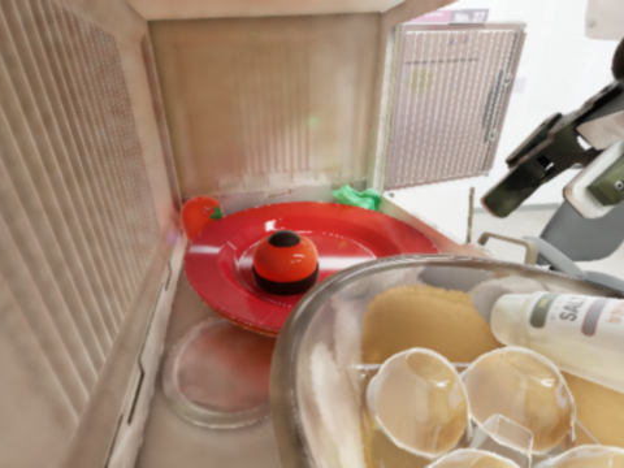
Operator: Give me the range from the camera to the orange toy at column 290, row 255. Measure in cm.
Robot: Roughly 26.2 cm from the viewpoint.
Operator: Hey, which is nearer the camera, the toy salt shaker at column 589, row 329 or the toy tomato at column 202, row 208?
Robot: That would be the toy salt shaker.
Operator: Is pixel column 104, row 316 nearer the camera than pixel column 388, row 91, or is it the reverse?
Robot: Pixel column 104, row 316, by the look of it.
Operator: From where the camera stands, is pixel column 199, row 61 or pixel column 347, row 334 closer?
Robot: It's pixel column 347, row 334.
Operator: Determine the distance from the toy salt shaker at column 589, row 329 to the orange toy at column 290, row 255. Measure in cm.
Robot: Straight line: 18.1 cm.
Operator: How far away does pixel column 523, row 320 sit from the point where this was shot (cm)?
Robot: Looks like 17.1 cm.
